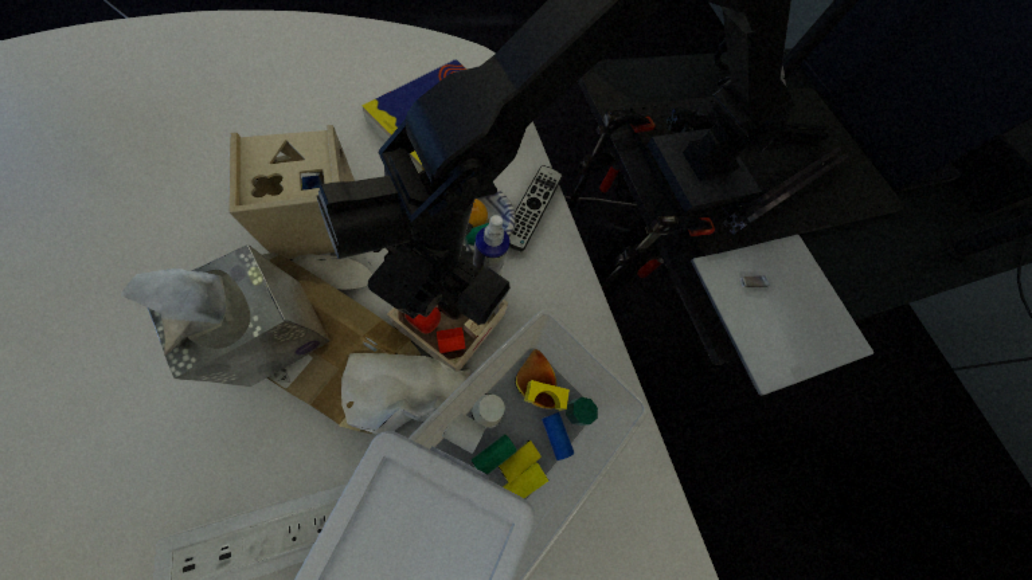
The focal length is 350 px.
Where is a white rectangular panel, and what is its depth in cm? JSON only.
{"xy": [777, 289], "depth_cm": 53.8}
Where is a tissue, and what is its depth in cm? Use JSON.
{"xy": [192, 293], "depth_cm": 35.4}
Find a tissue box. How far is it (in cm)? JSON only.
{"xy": [273, 317], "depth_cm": 38.3}
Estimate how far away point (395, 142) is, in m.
0.292
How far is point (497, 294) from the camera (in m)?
0.404
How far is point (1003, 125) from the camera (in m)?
0.540
